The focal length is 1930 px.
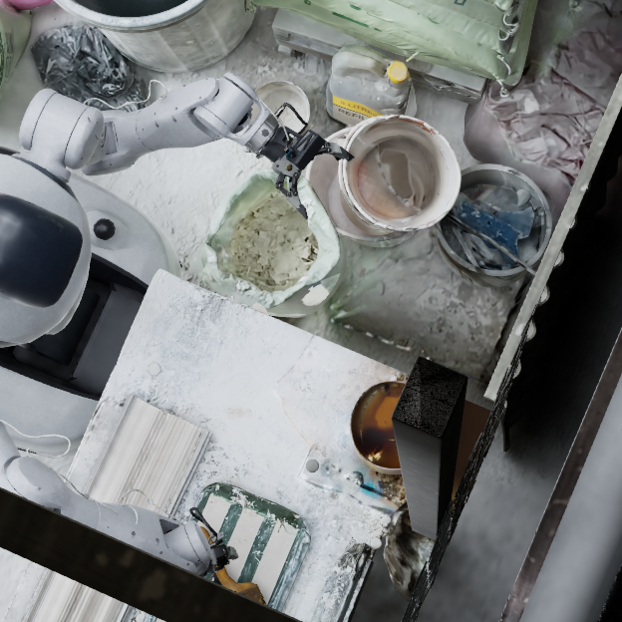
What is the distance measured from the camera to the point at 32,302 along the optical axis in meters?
3.035

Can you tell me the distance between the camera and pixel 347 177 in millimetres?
4148

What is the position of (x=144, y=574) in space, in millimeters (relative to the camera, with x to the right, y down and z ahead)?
(-154, 244, 1789)

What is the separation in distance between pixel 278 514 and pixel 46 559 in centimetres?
188.4

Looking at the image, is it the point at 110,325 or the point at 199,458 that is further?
the point at 110,325

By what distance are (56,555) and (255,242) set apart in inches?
97.65

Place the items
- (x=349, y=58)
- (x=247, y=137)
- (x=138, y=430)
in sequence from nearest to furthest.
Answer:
(x=247, y=137) → (x=138, y=430) → (x=349, y=58)

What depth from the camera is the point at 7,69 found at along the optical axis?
4571mm

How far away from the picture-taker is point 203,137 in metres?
3.505

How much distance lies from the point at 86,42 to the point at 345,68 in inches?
27.25

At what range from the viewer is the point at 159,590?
178.6 centimetres

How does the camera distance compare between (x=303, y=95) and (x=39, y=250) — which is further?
(x=303, y=95)

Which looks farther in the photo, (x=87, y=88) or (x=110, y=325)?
(x=87, y=88)

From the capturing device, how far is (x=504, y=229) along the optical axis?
444.9 cm

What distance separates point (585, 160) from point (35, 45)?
157.7 centimetres

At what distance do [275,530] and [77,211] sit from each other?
75.3 cm

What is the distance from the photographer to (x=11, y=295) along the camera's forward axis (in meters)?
3.018

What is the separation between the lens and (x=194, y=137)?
11.502 ft

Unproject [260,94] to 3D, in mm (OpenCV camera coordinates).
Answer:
(-120, -519, 4624)

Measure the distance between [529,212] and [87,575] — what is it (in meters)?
2.778

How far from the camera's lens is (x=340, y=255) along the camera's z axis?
4307 millimetres

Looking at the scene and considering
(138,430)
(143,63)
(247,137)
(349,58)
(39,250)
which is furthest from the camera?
(143,63)

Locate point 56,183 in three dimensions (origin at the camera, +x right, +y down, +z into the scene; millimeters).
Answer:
(-435, -217, 3301)
